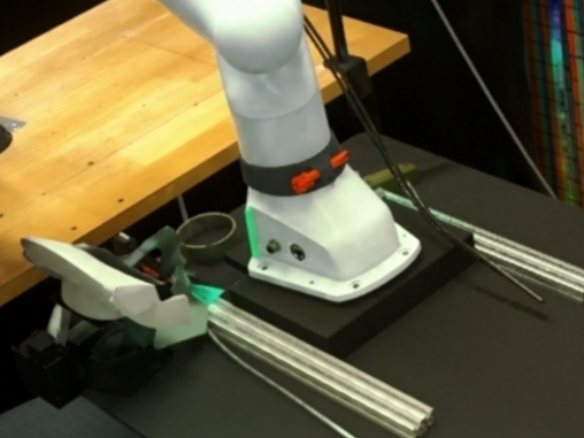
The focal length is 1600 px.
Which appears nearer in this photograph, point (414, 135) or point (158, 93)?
point (158, 93)

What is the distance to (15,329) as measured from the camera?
323.8 centimetres

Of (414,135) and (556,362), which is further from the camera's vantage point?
(414,135)

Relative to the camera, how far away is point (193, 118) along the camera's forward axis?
2.39 m

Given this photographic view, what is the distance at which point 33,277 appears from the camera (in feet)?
7.00

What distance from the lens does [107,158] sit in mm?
2339

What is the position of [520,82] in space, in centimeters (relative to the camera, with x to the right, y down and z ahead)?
(37.6, -22.6, 262.1)

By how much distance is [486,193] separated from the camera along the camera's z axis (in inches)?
82.60

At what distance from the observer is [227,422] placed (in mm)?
1804

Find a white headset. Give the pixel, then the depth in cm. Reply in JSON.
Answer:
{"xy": [140, 310], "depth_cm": 180.1}

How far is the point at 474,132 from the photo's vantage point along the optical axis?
2.75 metres

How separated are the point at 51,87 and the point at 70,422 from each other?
36.25 inches

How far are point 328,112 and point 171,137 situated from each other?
0.62m

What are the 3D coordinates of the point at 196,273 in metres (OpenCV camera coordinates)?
(-0.122, 0.069, 2.037)

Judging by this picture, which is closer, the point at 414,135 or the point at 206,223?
the point at 206,223

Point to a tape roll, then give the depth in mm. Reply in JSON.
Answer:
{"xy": [221, 220], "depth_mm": 2141}

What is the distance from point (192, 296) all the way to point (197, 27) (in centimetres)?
38.2

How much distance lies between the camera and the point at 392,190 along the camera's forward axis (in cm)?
213.6

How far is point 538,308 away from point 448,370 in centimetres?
14.5
